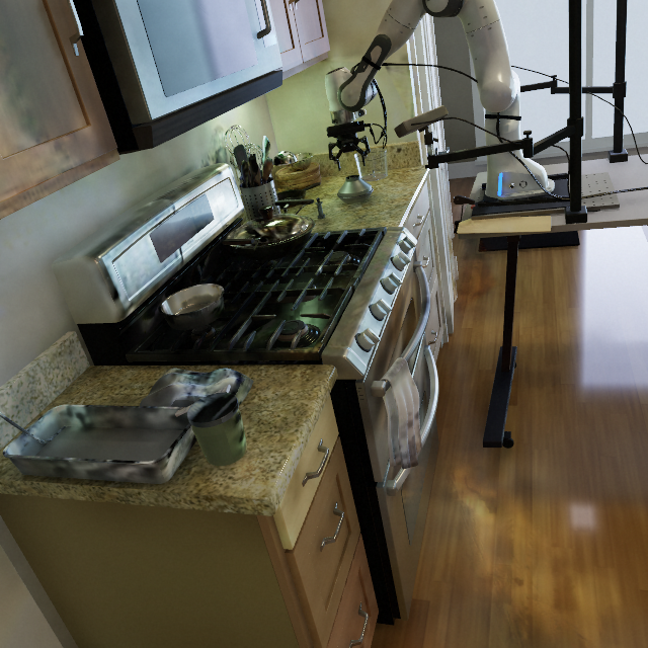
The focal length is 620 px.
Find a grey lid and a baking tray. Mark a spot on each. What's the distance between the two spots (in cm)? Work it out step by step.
Grey lid: at (359, 187), depth ≈ 228.1 cm
Baking tray: at (106, 429), depth ≈ 126.6 cm
Gap across the image ≈ 92.4 cm
Depth gap = 228.1 - 126.6 = 101.5 cm
Straight-line distance = √(gap across the image² + depth gap²) = √(92.4² + 101.5²) = 137.3 cm
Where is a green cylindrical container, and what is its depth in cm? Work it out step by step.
Position in the image: (221, 423)
Edges: (208, 394), (228, 464)
Apparent size = √((228 - 208)² + (464 - 394)²) = 73 px
Real size ≈ 12.8 cm
Distance from the camera = focal length × real size / apparent size = 620 × 12.8 / 73 = 108.7 cm
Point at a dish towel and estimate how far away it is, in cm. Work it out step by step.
Position in the image: (407, 416)
Edges: (396, 359), (408, 467)
Apparent size = √((408 - 396)² + (467 - 359)²) = 109 px
Real size ≈ 26.6 cm
Distance from the camera = focal length × real size / apparent size = 620 × 26.6 / 109 = 151.3 cm
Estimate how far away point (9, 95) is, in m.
0.950
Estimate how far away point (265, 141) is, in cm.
228.0
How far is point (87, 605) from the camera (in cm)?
139.1
